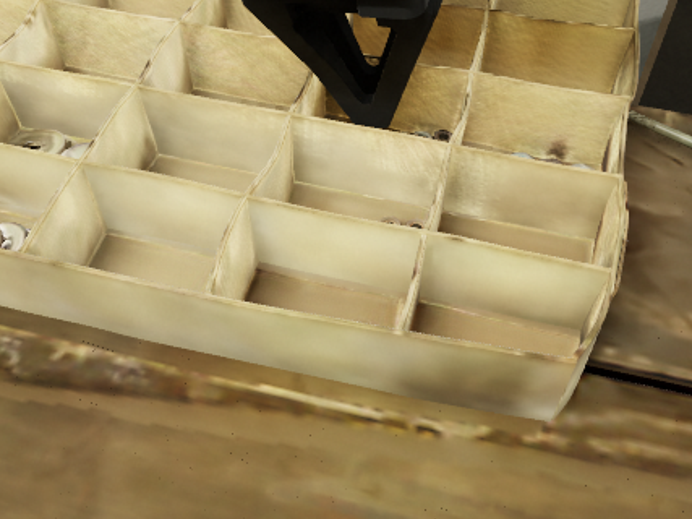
Work out how far the surface at (243, 141) is from the surface at (111, 320). A rough figure will do. Say it as you would aloud.
Answer:
Four inches
Work out how far the surface at (104, 114) is from the surface at (240, 403). A rough figure will do. Say it as you would aloud.
Answer:
Six inches
How far is the surface at (240, 403) from where the picture was taken? A rough figure will do. Say it as you would aloud.
Answer:
Eleven inches
What is the distance between the surface at (533, 274) and the surface at (571, 229), measured point to point? A rough figure will do. Say it as you would aloud.
Answer:
Two inches
Taking 5.1 inches as the threshold, is the surface at (533, 274) beyond it from the camera? Yes or no?
Answer:
Yes
